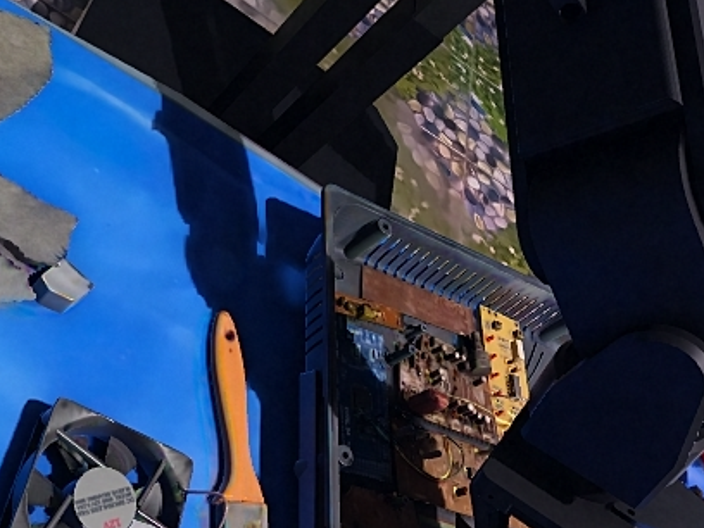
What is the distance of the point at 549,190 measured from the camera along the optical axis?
14.03 inches

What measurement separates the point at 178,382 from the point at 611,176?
0.237 meters

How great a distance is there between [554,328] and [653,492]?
1.011 feet

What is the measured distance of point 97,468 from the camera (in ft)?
1.145

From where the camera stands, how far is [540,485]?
39.1 centimetres

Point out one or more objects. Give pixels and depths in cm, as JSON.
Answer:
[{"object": "black cooling fan", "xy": [99, 504], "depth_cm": 34.1}]

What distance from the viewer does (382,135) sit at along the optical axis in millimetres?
1511

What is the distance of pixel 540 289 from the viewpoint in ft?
2.087

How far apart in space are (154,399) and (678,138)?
0.878 ft

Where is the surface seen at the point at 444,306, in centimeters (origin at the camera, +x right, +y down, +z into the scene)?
(6.2, 3.2, 60.7)

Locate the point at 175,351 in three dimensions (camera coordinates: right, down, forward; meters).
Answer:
(-0.102, 0.050, 0.442)

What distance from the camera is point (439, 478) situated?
1.681 ft

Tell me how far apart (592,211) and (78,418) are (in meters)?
0.239

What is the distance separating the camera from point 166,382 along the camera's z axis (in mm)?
428

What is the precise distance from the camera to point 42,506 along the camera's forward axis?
0.333m
